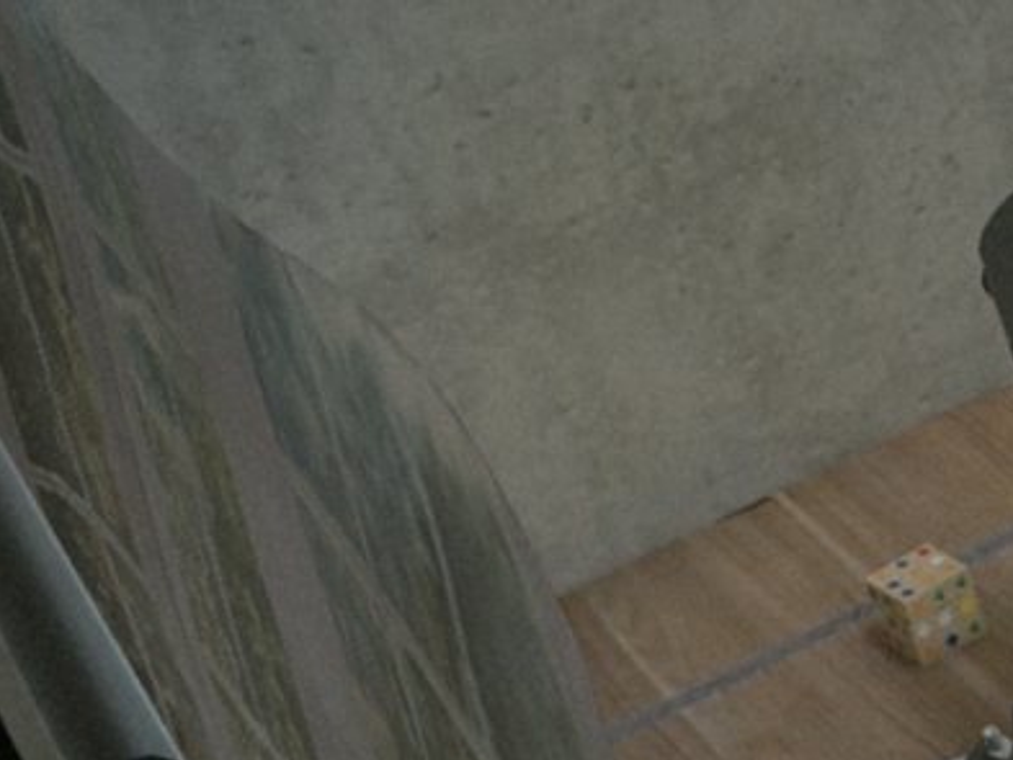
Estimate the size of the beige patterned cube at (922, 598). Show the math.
Real size ≈ 7.5 cm
Opposite edges: (901, 559), (952, 651)
Size in pixels = √((952 − 901)² + (651 − 559)²) = 105 px
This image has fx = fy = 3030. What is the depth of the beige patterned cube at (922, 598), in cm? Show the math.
Depth = focal length × real size / size in pixels = 3030 × 7.5 / 105 = 216.4 cm
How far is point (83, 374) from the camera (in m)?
1.370
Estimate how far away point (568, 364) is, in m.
2.280
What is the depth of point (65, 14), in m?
2.055
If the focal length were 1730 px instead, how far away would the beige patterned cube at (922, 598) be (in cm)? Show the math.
Depth = focal length × real size / size in pixels = 1730 × 7.5 / 105 = 123.6 cm
